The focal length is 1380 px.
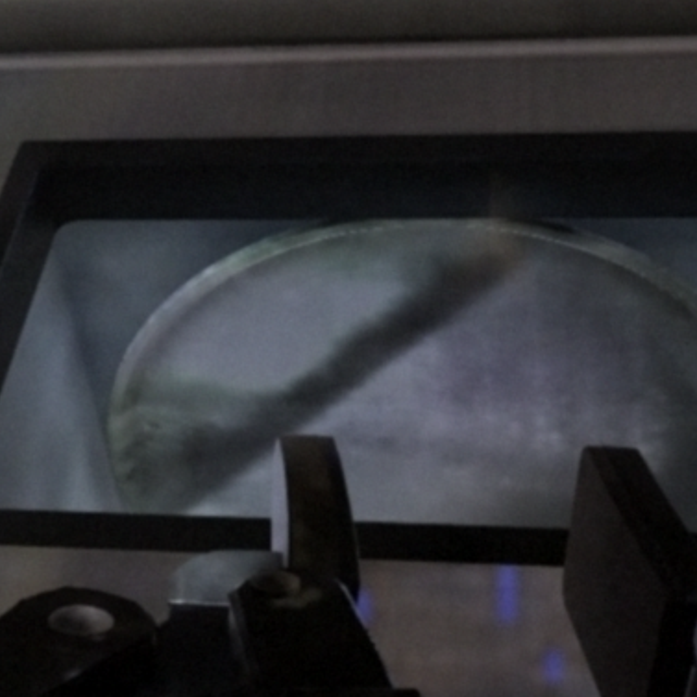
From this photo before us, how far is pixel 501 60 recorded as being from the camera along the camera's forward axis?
45.2cm

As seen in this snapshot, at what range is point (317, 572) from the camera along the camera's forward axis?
13.6 cm

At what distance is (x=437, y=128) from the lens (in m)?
0.43

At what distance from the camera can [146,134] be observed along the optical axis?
17.09 inches

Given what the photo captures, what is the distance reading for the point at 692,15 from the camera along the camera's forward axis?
470 millimetres

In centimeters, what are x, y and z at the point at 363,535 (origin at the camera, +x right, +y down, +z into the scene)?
(0.3, 4.2, 31.5)

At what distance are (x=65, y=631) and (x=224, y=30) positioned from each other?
391mm

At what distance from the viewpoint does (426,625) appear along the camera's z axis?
0.30m

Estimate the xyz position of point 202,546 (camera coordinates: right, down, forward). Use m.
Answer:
(-0.034, 0.045, 0.314)

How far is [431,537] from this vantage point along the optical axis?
1.029ft

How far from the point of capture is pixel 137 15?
0.48 metres

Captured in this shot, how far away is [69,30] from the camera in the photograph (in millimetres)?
486

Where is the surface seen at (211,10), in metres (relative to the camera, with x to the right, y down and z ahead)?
(-0.048, -0.118, 0.478)
